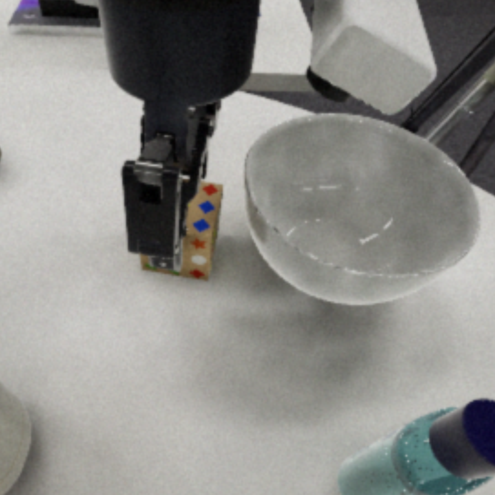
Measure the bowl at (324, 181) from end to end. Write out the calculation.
Actual size: about 15.2 cm
Endpoints: (244, 209), (480, 209)
Apparent size = 480 - 244 = 236 px
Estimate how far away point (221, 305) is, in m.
0.302
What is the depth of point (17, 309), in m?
0.294
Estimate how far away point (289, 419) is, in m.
0.255
